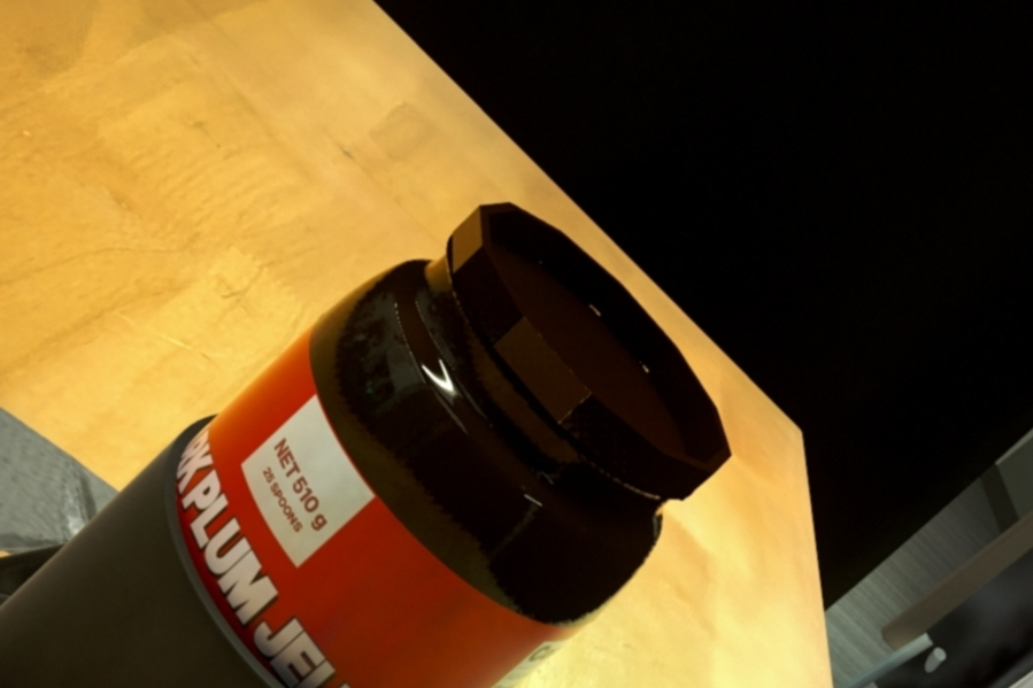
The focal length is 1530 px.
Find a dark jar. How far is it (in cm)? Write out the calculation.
Position in the image: (363, 545)
Opposite edges: (310, 325), (580, 631)
Size in the image = √((580 − 310)² + (631 − 325)²) = 408 px
Physical size ≈ 6.7 cm
Distance from the camera = focal length × physical size ÷ size in the image = 1530 × 6.7 ÷ 408 = 25.1 cm
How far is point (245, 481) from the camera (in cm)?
24.7
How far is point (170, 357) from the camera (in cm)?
42.4
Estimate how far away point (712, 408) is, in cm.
27.5
